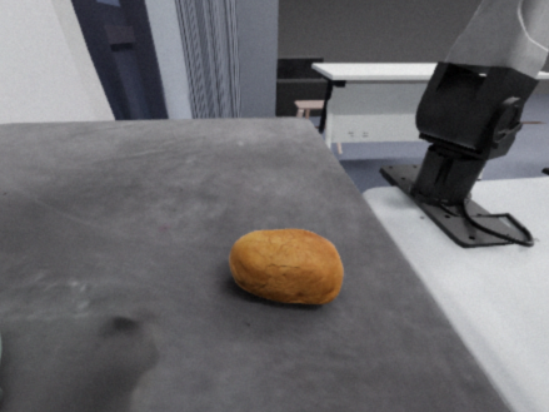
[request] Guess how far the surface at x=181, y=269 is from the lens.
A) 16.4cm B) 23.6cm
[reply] B
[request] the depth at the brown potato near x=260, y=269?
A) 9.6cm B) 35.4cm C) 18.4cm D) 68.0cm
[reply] C
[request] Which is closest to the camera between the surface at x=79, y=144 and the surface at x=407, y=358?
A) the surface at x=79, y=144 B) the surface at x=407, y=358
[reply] B
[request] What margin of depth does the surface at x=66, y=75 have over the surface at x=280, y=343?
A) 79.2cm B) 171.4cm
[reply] A
